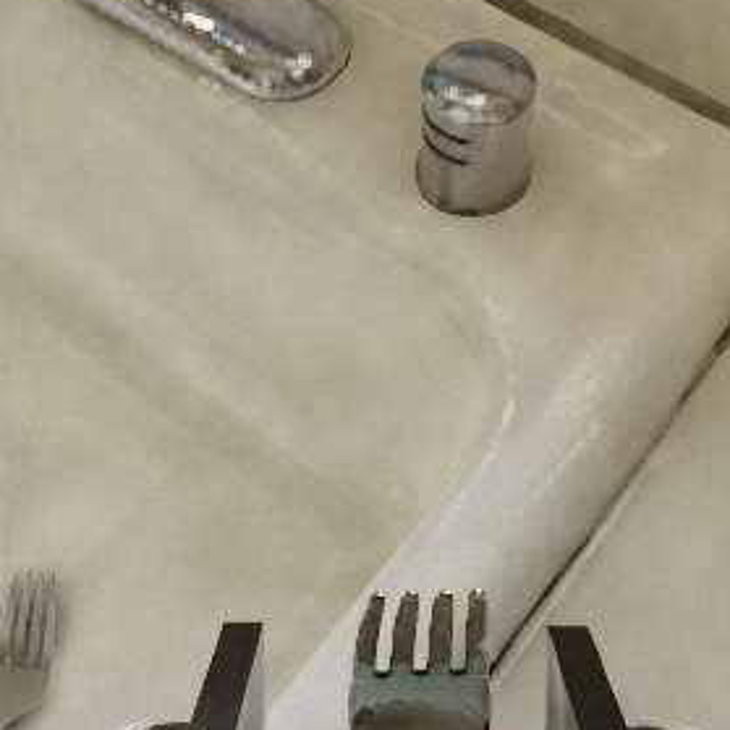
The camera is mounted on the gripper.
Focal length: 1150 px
ok so the sink faucet at (257, 37) and the chrome air gap cap at (472, 92), which one is further away from the camera in this shot
Use a full sentence.
=> Between the chrome air gap cap at (472, 92) and the sink faucet at (257, 37), the one that lies farther from the camera is the sink faucet.
the depth at the spot at pixel (150, 652) (centimeters)? Use a full sentence.
=> Looking through the camera, the spot at pixel (150, 652) is about 55.2 centimeters away.
At what distance from the camera does the spot at pixel (401, 357) appear (centimeters)? Use a full sentence.
=> The depth of the spot at pixel (401, 357) is 47.4 centimeters.
Check which of the spot at pixel (341, 383) and the spot at pixel (501, 521) is farther from the camera. Use a full sentence.
=> Between the spot at pixel (341, 383) and the spot at pixel (501, 521), the more distant from the lens is the spot at pixel (341, 383).
how much further back is the spot at pixel (37, 37) compared to the spot at pixel (503, 493)
(Unit: centimeters) Use a full sentence.
=> The depth of the spot at pixel (37, 37) minus the depth of the spot at pixel (503, 493) comes out to 13.1 centimeters.
I'd like the distance from the camera to the spot at pixel (276, 249). (Unit: centimeters) Use a full sentence.
=> The depth of the spot at pixel (276, 249) is 48.4 centimeters.
How far does the sink faucet at (257, 37) sit from the chrome air gap cap at (472, 92) (centimeters)? Use a full sentence.
=> The chrome air gap cap at (472, 92) and the sink faucet at (257, 37) sit about 11.4 centimeters from each other.
